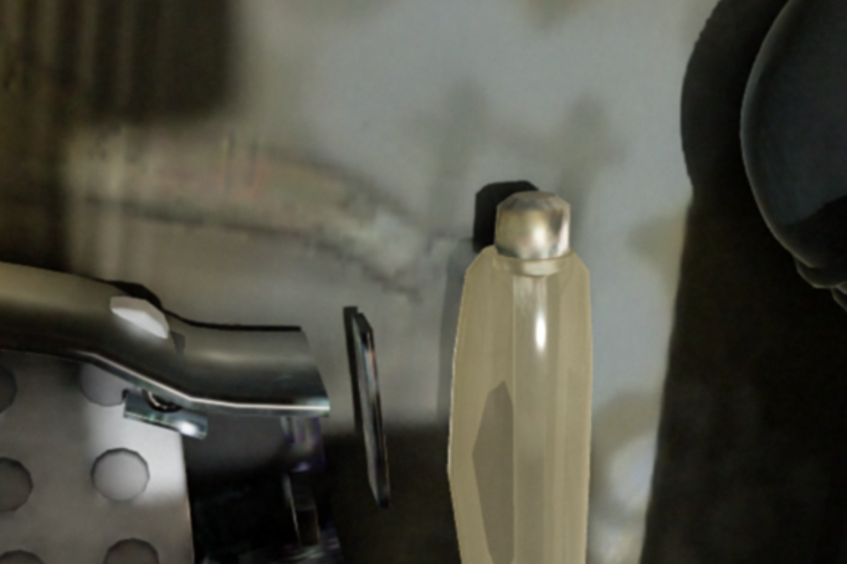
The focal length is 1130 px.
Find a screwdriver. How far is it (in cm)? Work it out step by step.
Pixel: (546, 334)
Edges: (455, 523), (586, 522)
Apparent size = sqrt((586 - 455)^2 + (523 - 522)^2) = 131 px
Physical size: about 1.4 cm
Depth = focal length * physical size / apparent size = 1130 * 1.4 / 131 = 12.1 cm
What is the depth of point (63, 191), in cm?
11.2
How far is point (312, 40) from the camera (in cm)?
10.9
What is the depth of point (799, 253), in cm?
10.7
